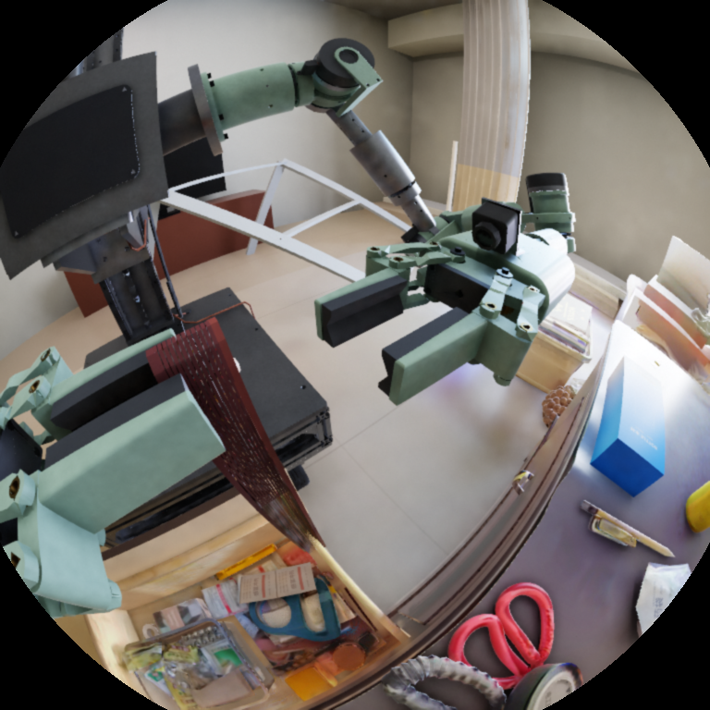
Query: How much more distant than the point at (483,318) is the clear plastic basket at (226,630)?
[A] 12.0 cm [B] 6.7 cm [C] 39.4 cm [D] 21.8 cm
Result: A
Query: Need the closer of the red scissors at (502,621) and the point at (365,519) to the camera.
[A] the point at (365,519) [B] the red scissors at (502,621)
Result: B
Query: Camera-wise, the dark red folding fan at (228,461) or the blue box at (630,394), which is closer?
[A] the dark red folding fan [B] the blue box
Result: A
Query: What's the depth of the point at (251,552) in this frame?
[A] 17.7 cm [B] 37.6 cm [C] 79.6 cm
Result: B
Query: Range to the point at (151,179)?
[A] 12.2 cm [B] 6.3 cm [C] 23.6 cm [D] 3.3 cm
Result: C
